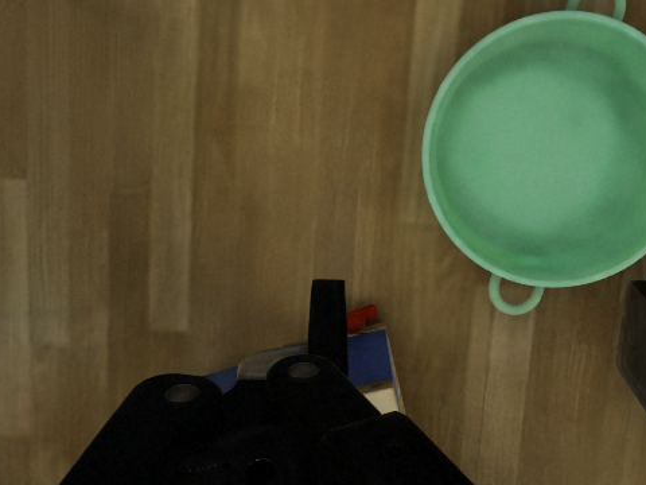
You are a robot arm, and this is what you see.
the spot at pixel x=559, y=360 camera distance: 49.9 centimetres
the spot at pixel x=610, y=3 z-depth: 46.0 centimetres
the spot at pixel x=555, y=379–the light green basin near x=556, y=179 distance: 13.3 centimetres
